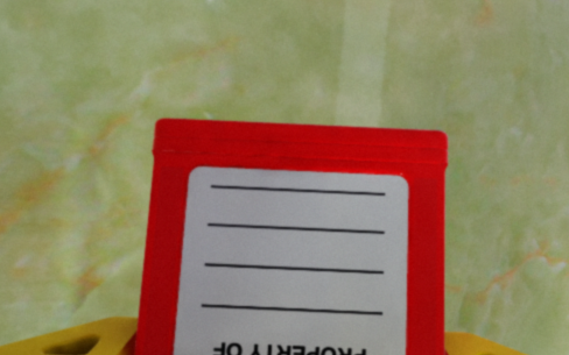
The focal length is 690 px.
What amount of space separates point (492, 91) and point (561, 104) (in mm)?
50

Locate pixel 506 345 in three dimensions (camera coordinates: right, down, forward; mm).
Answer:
(103, 78, 319)

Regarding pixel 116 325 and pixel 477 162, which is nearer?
pixel 116 325

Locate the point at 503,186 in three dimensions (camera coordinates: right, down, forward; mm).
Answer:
(99, 4, 307)

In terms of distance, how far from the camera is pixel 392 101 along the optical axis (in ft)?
0.877

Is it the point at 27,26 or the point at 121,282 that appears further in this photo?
the point at 121,282

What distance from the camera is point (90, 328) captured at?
3.53 inches

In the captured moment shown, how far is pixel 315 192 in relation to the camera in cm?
8.7

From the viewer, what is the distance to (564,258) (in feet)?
1.106

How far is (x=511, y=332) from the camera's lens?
1.051 feet

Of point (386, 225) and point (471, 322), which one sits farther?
point (471, 322)

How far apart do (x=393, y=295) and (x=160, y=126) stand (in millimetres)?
36

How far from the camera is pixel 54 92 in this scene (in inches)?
7.87

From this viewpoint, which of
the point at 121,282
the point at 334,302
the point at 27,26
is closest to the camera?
the point at 334,302

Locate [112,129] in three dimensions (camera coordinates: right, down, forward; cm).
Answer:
(-5.2, -1.4, 21.0)

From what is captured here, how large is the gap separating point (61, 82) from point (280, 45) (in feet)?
0.246

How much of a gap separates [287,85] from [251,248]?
0.526 feet

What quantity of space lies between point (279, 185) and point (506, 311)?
259 millimetres

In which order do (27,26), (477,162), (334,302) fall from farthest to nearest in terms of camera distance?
(477,162) > (27,26) > (334,302)

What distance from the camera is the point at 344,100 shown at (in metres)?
0.255

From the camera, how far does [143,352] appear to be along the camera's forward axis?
3.31 inches

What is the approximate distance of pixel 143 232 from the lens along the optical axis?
0.219 m

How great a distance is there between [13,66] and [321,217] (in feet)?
0.453
